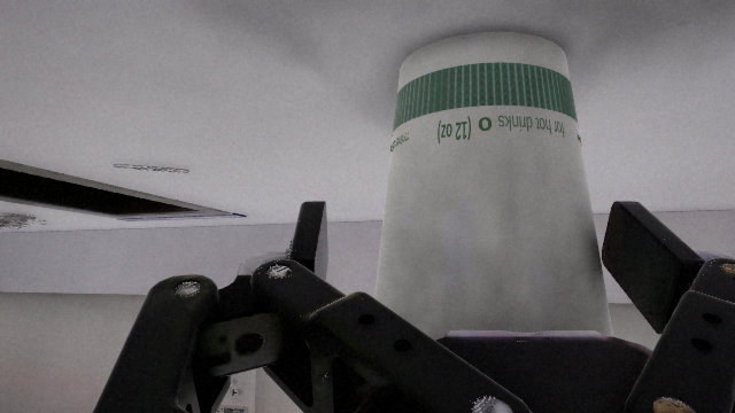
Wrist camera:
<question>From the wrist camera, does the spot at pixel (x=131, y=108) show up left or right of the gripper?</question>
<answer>Confirmed: left.</answer>
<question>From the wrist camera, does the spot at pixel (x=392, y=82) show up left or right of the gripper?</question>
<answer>Confirmed: left.</answer>
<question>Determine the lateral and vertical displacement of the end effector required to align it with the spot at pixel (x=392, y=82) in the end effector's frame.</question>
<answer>Shift 2.1 cm to the left and 3.2 cm up.</answer>
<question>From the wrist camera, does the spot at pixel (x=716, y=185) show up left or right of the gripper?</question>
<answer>Confirmed: right.</answer>
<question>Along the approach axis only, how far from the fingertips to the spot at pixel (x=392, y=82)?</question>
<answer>About 4.8 cm.</answer>
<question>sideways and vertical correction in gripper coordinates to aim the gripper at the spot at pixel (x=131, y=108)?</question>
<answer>The sideways and vertical offset from the gripper's axis to the spot at pixel (x=131, y=108) is 13.7 cm to the left and 1.4 cm up.</answer>
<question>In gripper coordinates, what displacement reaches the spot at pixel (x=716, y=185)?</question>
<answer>In the end effector's frame, the offset from the fingertips to the spot at pixel (x=716, y=185) is 24.2 cm to the right, 8.4 cm down and 21.7 cm forward.</answer>
